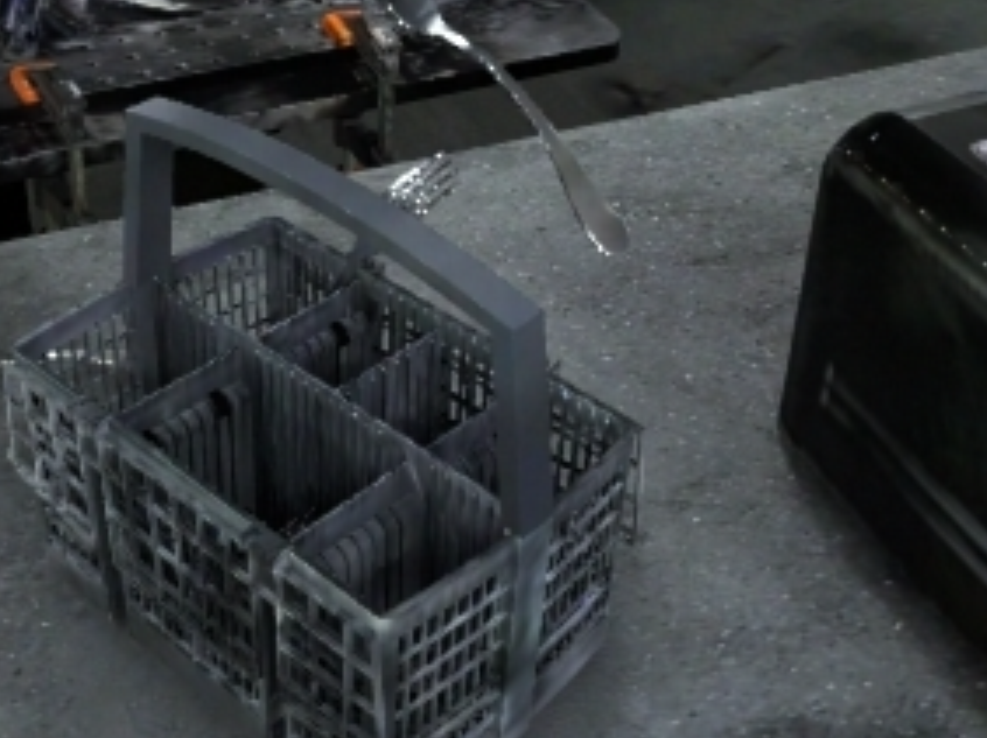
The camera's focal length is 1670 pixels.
**Question:** Give me the depth of the dark grey cutlery basket located at (421,529). Use inches. Just the number.
**Answer:** 25.8

**Question:** Would the dark grey cutlery basket located at (421,529) make it through a 15 inches-wide passage? True or false?
**Answer:** True.

**Question:** At what distance from the camera does the utensil located at (600,215) appear (inches)? Just the number.
**Answer:** 28.1

